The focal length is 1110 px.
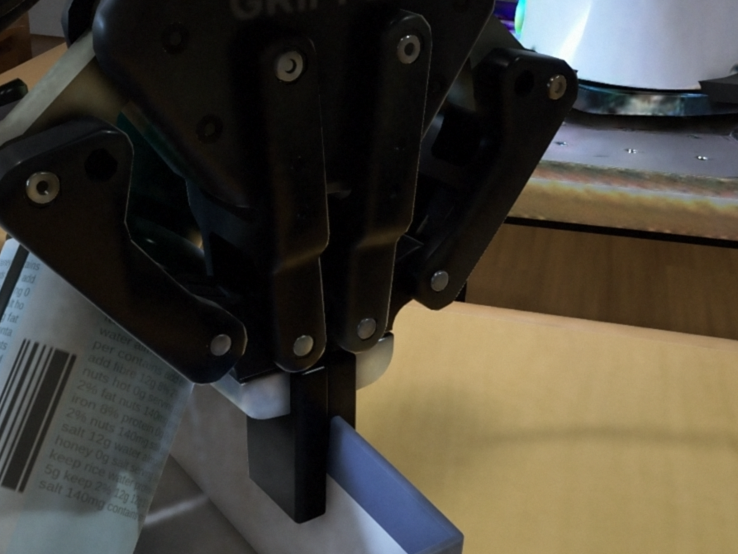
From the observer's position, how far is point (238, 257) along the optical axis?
22.8cm

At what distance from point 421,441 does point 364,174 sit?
0.27 metres

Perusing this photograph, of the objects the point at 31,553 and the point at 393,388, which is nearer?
the point at 31,553

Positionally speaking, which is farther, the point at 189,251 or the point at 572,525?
the point at 572,525

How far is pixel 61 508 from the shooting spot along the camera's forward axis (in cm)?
21.8

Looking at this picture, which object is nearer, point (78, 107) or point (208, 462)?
point (78, 107)

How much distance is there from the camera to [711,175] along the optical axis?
61.0 cm

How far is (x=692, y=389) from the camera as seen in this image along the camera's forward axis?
0.51 metres

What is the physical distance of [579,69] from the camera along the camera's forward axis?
2.196 feet

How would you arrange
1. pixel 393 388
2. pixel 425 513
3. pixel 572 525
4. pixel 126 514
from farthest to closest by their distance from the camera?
pixel 393 388, pixel 572 525, pixel 126 514, pixel 425 513

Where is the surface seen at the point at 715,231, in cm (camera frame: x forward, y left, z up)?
(62.2, -19.5, 2.5)

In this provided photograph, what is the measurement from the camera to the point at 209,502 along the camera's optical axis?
0.952ft

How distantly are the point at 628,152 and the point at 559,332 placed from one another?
13.9 centimetres

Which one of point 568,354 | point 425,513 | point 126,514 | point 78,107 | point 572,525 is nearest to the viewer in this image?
point 78,107

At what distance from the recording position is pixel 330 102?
0.20m

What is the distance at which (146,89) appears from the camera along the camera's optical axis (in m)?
0.18

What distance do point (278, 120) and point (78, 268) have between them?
4.1 centimetres

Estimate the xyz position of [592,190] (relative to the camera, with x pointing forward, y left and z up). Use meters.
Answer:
(0.622, -0.126, 0.048)

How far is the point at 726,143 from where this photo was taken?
26.17 inches

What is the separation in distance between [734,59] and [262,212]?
0.55 metres

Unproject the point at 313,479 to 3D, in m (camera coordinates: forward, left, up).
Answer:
(0.235, 0.012, -0.043)

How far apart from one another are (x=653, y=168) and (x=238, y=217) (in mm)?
449

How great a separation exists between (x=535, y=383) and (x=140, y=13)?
0.36 meters
